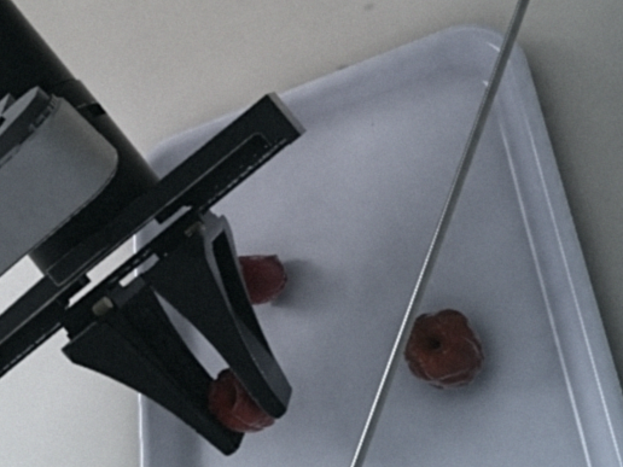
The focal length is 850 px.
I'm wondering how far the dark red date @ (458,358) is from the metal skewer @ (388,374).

Roughly 106 mm

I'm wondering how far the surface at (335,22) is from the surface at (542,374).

Roughly 183 mm

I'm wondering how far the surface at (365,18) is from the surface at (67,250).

Roughly 183 mm

